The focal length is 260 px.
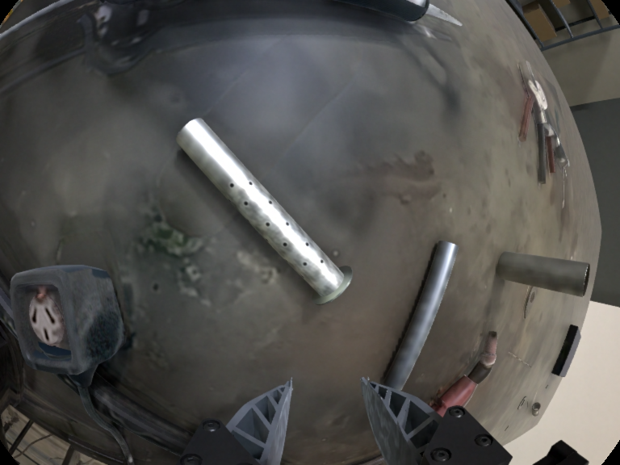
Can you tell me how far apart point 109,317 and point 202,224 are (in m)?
0.094

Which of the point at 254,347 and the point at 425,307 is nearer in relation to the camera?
the point at 254,347

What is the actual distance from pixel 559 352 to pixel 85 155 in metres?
1.243

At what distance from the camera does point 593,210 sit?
0.621 metres

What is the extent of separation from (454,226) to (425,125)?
0.369 feet

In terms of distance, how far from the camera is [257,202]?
155 mm

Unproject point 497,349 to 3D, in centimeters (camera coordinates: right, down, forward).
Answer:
(31.6, 19.8, 32.0)

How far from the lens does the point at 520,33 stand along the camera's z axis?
0.344m

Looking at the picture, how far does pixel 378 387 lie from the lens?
0.340 feet

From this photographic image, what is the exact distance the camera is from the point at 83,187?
5.34 inches

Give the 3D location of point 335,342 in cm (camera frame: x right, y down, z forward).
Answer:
(2.2, 9.7, 21.1)

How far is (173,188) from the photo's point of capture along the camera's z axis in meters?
0.161

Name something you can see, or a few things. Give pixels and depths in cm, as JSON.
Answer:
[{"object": "blue-grey electrical plug", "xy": [69, 324], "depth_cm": 8.9}, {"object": "pliers", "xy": [531, 85], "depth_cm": 30.6}, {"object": "red welding torch", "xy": [487, 361], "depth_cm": 25.9}, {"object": "perforated grey steel tube", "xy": [208, 162], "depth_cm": 14.6}, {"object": "dark block", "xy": [564, 355], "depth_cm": 52.0}, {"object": "dull dark grey tube", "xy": [525, 271], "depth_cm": 24.3}]

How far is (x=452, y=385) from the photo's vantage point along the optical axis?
0.896 ft

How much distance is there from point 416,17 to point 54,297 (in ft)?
1.290

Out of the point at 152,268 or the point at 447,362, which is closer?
the point at 152,268

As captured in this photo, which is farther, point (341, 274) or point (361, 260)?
point (361, 260)

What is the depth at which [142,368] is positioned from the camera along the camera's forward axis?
0.157 metres
